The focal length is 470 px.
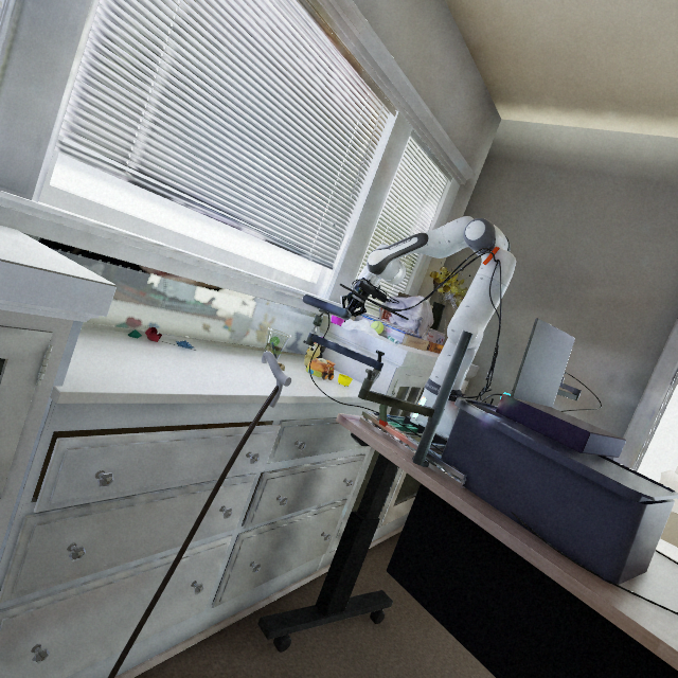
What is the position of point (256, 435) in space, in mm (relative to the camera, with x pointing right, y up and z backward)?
(-232, -274, -1332)

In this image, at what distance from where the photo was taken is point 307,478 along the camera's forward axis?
5.533ft

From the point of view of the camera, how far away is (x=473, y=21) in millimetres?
2152

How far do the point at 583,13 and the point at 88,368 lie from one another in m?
2.184

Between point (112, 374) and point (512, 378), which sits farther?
point (512, 378)

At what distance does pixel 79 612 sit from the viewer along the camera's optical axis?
42.78 inches

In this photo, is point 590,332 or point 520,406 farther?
point 590,332

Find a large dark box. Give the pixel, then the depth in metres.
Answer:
(619, 499), 0.977 metres

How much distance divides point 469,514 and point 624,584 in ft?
1.099

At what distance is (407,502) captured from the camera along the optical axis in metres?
2.761

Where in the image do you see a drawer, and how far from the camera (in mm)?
[148, 521], 1152 mm

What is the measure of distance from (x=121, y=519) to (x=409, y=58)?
2044 mm

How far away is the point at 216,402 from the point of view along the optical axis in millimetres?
1174

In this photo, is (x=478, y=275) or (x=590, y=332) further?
(x=590, y=332)

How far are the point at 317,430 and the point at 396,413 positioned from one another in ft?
2.144

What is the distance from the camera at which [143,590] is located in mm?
1229

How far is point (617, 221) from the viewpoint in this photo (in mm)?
2547

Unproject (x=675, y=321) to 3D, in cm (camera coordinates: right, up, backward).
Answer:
(168.3, 8.7, -236.0)

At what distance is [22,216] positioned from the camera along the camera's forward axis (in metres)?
1.098
